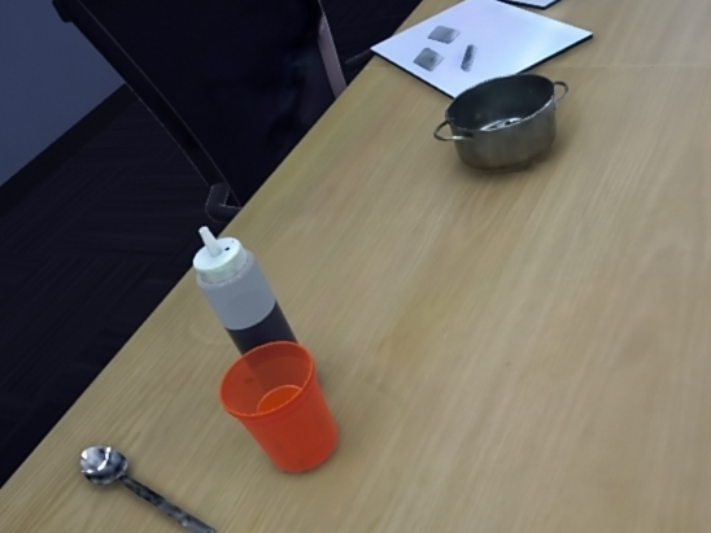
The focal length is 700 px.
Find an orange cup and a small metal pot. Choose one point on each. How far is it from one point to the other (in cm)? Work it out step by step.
Orange cup: at (297, 448), depth: about 53.3 cm
Small metal pot: at (510, 153), depth: about 74.2 cm
Offset across the image: about 35.5 cm
Depth offset = 74.2 - 53.3 = 20.9 cm
Distance = sqrt(offset across the image^2 + depth offset^2) = sqrt(35.5^2 + 20.9^2) = 41.2 cm
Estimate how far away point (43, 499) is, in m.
0.627
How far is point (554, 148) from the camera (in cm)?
77.0
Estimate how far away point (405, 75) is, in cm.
102.0
